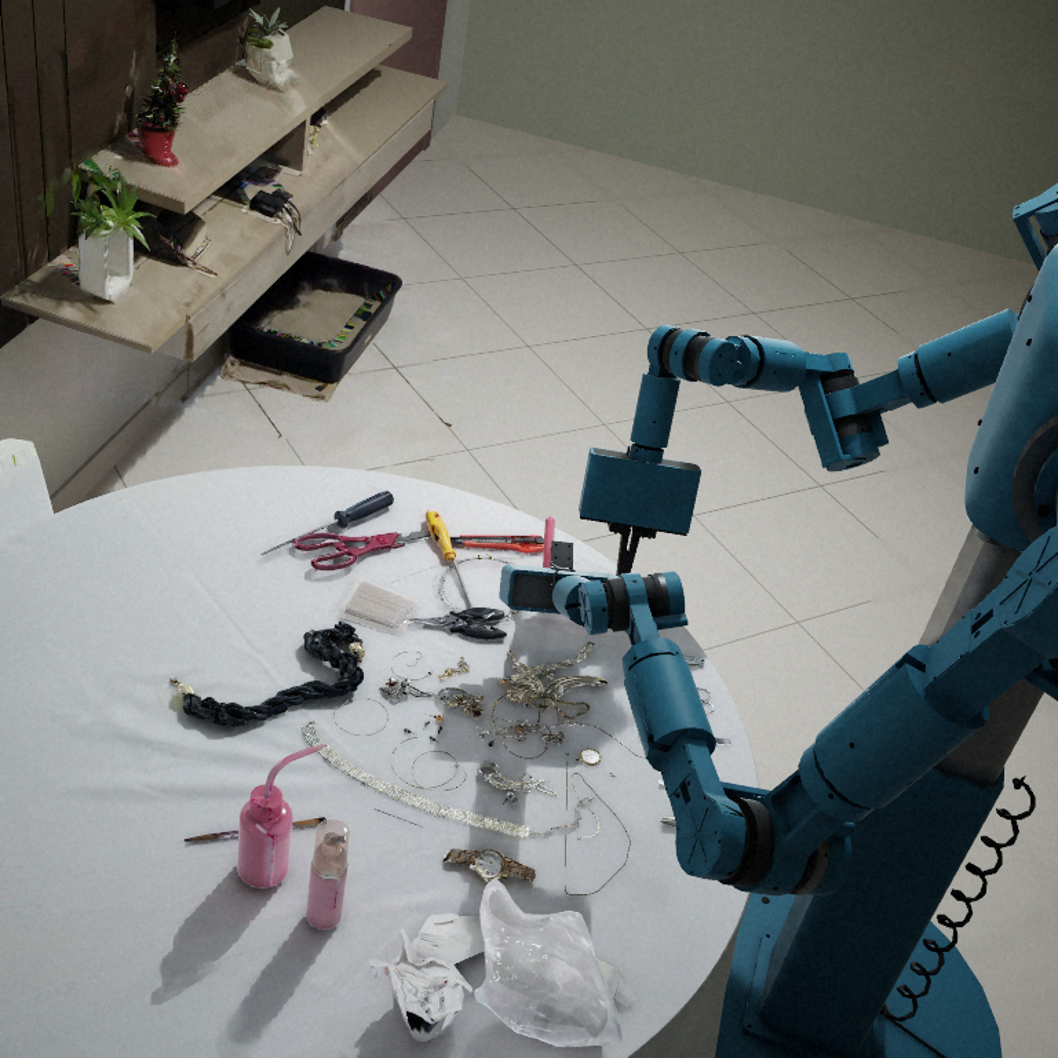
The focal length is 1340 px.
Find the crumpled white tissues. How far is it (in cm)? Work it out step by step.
Position in the image: (424, 991)
Opposite edges: (392, 961), (452, 1020)
Size in pixels = √((452 − 392)² + (1020 − 961)²) = 84 px
Physical size ≈ 7.9 cm
Distance = focal length × physical size ÷ size in pixels = 1340 × 7.9 ÷ 84 = 126.0 cm
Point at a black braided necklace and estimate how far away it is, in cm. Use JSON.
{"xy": [219, 715], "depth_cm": 149.1}
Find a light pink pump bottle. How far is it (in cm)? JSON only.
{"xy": [323, 891], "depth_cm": 127.6}
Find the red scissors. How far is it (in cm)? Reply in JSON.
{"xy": [400, 539], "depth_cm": 180.6}
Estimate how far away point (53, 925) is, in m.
1.271
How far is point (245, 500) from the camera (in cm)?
183.0
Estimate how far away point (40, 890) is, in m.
1.298
